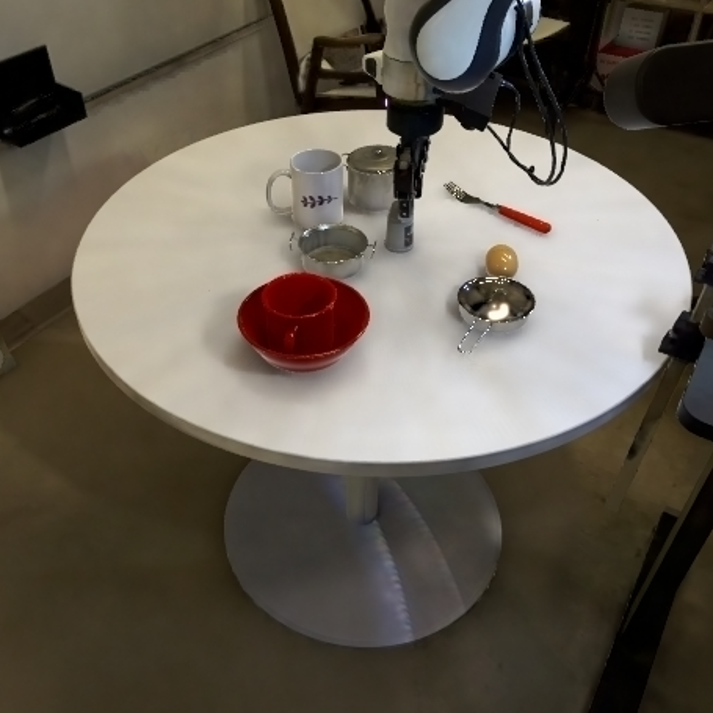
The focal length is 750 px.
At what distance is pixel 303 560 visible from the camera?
5.048 feet

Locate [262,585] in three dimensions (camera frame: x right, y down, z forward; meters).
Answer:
(-0.192, 0.466, 1.498)

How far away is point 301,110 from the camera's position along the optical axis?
7.866ft

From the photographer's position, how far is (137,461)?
175.6 cm

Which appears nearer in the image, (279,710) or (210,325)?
(210,325)

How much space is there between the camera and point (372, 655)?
55.68 inches

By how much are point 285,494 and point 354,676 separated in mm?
431

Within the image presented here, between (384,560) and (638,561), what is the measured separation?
1.733 ft

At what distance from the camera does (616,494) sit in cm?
107.4

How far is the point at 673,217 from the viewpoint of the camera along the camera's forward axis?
2.597 meters

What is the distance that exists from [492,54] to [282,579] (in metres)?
1.092

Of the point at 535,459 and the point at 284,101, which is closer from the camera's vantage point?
the point at 535,459

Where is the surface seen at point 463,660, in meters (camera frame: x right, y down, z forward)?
(0.200, 0.575, 1.414)

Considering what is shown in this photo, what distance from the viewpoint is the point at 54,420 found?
1849 millimetres

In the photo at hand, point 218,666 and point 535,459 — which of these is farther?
point 535,459

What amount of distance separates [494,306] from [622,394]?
0.191m

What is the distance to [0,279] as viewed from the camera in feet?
6.378
